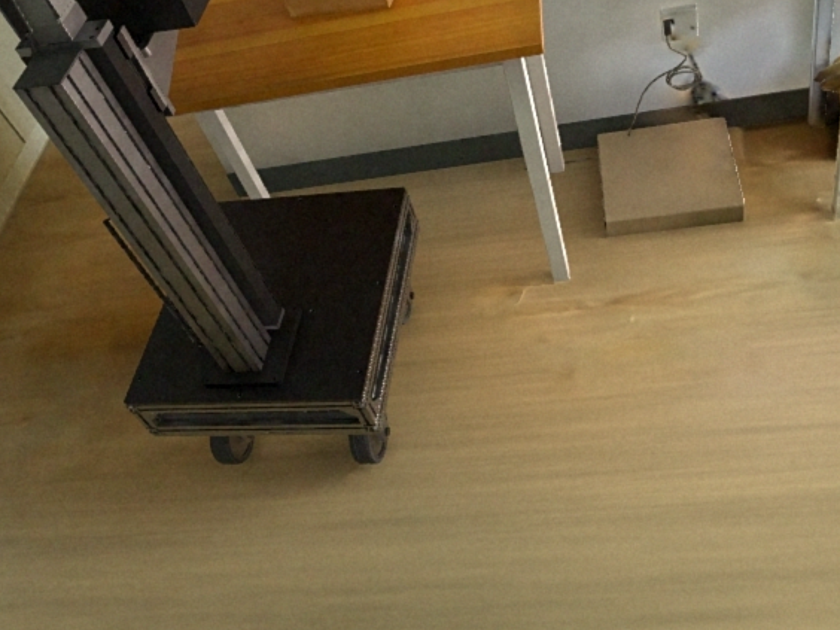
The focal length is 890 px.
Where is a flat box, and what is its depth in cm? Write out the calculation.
Location: (666, 197)
Edges: (601, 185), (736, 168)
Size in the image = sqrt((736 - 601)^2 + (185 - 168)^2) = 136 px
Real size: about 34.2 cm
Depth = focal length * real size / size in the image = 890 * 34.2 / 136 = 223.8 cm
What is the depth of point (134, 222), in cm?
146.3
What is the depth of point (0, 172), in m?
2.943
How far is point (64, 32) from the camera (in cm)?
128.5
